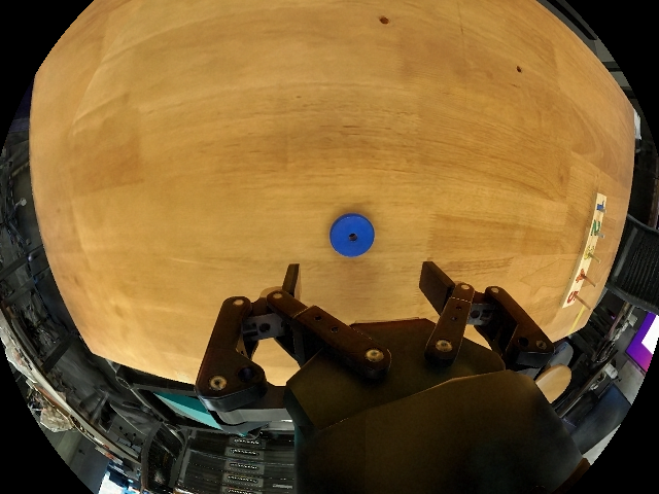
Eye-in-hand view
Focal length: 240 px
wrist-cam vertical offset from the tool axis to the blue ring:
0.02 m up
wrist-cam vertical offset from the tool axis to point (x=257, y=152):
0.08 m up
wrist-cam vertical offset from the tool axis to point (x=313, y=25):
0.20 m up
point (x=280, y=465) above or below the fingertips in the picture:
Below
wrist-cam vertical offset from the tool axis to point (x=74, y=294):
0.07 m down
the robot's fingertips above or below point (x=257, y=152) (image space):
Below
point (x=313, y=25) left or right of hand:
Left
